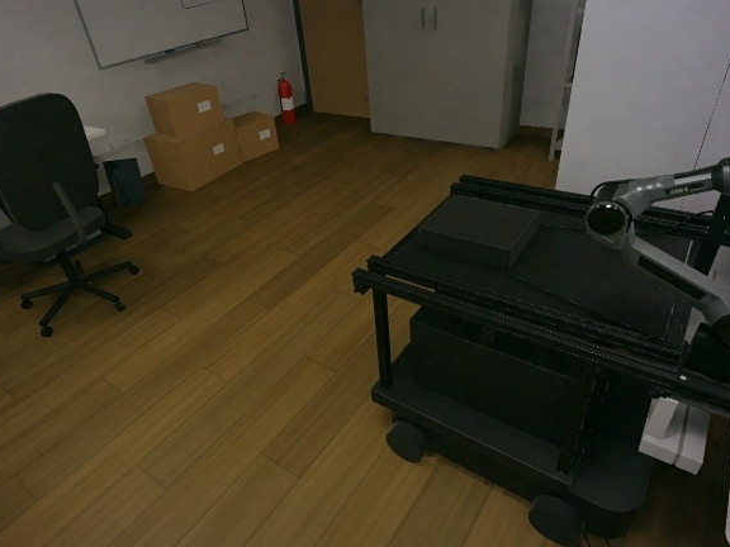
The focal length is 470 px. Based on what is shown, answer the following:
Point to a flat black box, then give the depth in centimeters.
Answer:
(475,234), 129.0 centimeters

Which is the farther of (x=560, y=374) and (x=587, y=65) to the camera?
(x=587, y=65)

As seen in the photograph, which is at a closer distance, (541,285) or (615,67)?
(541,285)

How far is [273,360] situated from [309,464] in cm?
56.6

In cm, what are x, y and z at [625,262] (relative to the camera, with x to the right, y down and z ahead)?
(46.0, -1.9, 87.2)

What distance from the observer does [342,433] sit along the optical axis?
1.773 metres

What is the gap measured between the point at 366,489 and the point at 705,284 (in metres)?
1.177

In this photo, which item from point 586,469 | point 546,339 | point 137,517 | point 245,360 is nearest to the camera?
point 546,339

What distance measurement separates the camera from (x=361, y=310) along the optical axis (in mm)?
2355

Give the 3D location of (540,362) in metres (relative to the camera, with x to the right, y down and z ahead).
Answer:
(0.464, 0.238, 1.293)

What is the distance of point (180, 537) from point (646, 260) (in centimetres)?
152.4

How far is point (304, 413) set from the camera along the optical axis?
1.861 m

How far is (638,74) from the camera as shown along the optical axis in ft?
5.014

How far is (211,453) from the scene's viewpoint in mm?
1734

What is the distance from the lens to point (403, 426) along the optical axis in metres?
1.621

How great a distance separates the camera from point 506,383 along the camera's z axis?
137.9 centimetres

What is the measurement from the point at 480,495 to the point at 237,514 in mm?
795

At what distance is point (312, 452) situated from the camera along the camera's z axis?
5.624 ft
